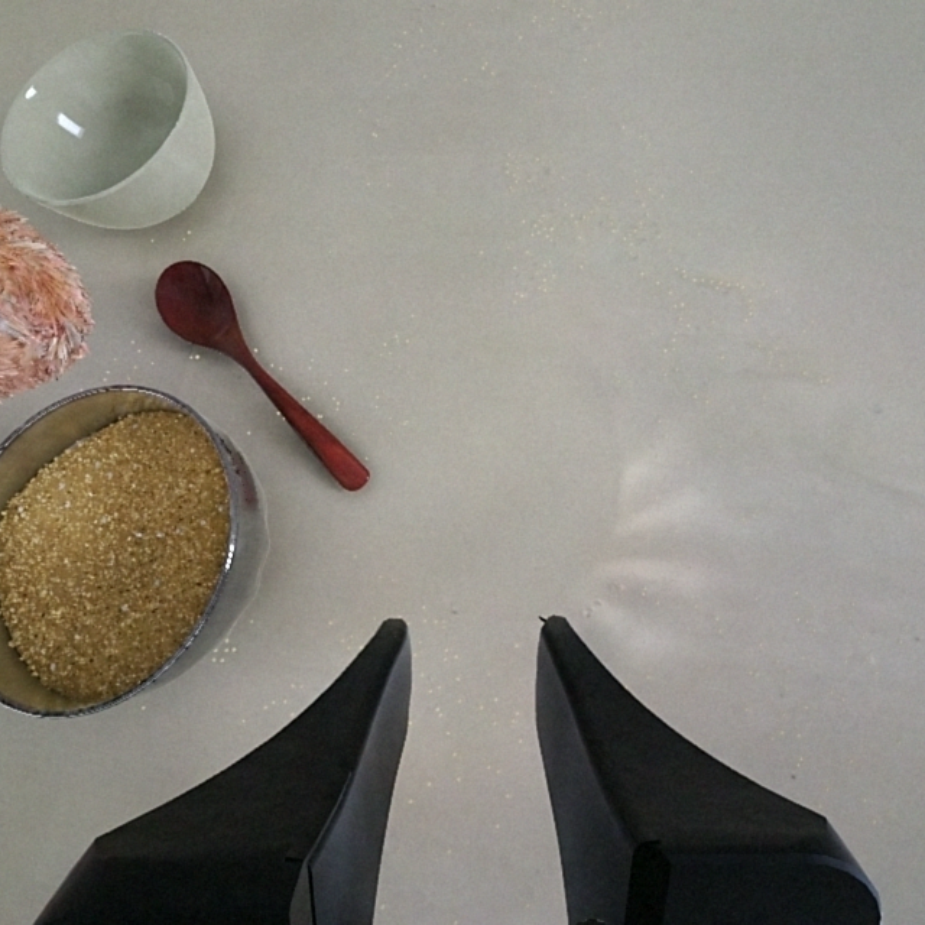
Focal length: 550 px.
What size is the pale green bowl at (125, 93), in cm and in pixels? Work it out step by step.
True size ≈ 12.0 cm
Edges: (13, 184), (202, 90)
Apparent size = sqrt((202 - 13)^2 + (184 - 90)^2) = 211 px
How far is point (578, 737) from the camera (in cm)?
7.9
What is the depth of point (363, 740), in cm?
7.7
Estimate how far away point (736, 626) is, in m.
0.240
